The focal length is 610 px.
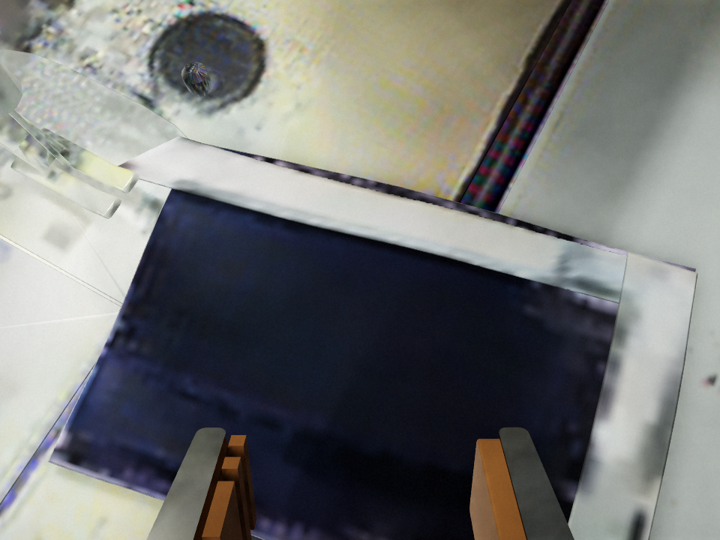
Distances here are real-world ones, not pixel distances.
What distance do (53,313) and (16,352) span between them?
1.0 centimetres

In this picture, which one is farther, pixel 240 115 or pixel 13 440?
pixel 240 115

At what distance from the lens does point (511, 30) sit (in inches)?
5.54

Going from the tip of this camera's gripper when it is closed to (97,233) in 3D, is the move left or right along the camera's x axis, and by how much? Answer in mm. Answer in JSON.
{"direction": "left", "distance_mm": 55}

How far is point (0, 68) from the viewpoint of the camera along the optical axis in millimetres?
92

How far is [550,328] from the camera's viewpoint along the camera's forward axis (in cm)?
11.7

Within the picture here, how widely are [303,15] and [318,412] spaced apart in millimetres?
92

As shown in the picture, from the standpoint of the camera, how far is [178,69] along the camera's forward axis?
0.457 ft

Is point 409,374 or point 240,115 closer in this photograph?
point 409,374

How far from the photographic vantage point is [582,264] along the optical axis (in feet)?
0.394

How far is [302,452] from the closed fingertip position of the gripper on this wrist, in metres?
0.028

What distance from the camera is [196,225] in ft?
0.411

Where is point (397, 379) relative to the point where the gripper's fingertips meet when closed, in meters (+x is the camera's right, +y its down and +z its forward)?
(0.007, -0.008, 0.029)

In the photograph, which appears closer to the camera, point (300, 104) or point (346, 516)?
point (346, 516)

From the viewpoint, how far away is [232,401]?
11.4cm

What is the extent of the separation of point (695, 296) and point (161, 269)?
108mm

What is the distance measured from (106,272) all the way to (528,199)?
8.9 cm

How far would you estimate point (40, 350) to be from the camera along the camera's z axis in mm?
120

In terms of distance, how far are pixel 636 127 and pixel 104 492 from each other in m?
0.132

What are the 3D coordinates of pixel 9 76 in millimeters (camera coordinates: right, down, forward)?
(-54, -30, 94)

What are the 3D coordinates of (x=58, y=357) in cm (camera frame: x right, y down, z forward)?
(-5.9, 1.7, 12.0)

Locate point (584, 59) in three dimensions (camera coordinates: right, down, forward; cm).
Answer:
(5.2, -4.9, 13.9)

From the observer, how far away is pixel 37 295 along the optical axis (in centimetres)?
12.4

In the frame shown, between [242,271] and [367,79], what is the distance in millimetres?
53
